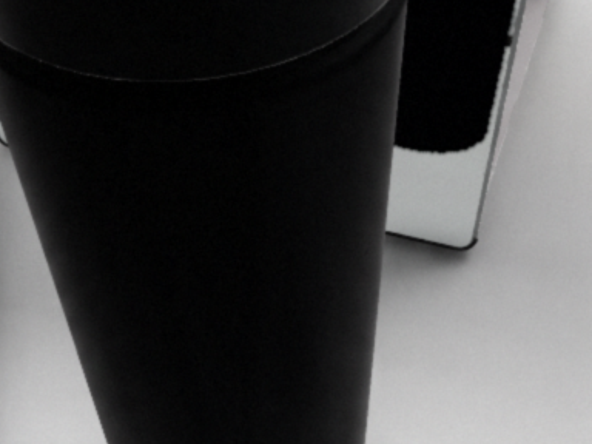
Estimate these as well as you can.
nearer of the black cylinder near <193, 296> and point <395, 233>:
The black cylinder near <193, 296>.
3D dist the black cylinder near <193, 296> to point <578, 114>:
10.8 inches.
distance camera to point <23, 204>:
12.7 inches.
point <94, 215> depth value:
4.6 inches.
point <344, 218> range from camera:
5.0 inches.
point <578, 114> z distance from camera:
14.1 inches.
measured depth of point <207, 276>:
4.8 inches.
